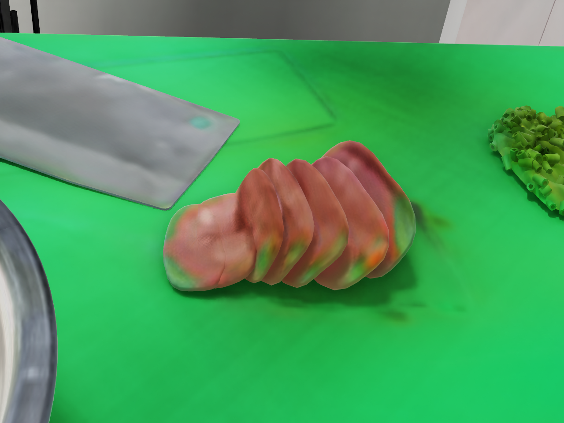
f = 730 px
The distance from the camera to the meat slice at <200, 265> is 0.290 m.
Measured from the camera, the farther of the cleaver at <133, 154> and pixel <478, 105> is pixel <478, 105>.
The range from the camera to pixel <448, 172> is 0.373 m.
Along the camera's viewing axis, pixel <334, 317> is 0.287 m out.
Between the meat slice at <200, 265> and pixel <448, 172>, the distance is 0.149 m.
From the camera, pixel <67, 120> is more distant than pixel <523, 320> by 0.065 m.
